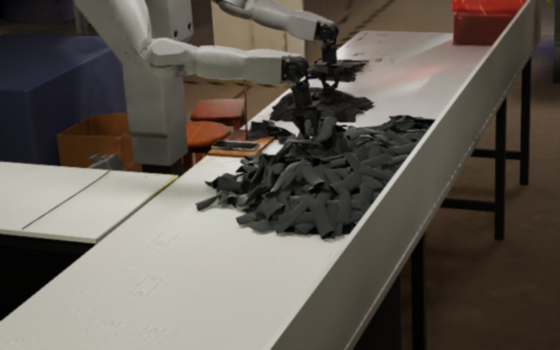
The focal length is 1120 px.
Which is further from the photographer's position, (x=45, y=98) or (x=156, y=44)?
(x=45, y=98)

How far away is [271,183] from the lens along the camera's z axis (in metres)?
3.456

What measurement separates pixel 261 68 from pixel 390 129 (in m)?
0.487

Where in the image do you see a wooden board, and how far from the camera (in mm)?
[264,143], 4033 mm

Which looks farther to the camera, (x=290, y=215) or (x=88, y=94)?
(x=88, y=94)

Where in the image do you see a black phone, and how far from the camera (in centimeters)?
[227, 144], 400.5 centimeters

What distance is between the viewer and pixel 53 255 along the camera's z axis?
343.8 cm

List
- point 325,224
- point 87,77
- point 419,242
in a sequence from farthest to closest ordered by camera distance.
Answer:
point 87,77 → point 419,242 → point 325,224

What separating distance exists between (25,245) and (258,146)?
947 millimetres

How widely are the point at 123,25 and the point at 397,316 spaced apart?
1.283 metres

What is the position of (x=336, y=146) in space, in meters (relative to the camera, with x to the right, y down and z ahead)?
(0.183, -0.092, 3.624)

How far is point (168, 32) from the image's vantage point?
394.5 cm

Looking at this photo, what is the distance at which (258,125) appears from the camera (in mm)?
4162

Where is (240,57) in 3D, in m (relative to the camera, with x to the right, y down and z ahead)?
(-0.126, -0.372, 3.524)

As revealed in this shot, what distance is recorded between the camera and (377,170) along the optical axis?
3446 millimetres

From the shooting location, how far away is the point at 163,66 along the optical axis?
355.4 cm

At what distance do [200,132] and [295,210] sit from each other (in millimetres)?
1543

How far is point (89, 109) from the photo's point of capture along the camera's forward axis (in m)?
5.398

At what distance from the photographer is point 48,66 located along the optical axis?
17.210ft
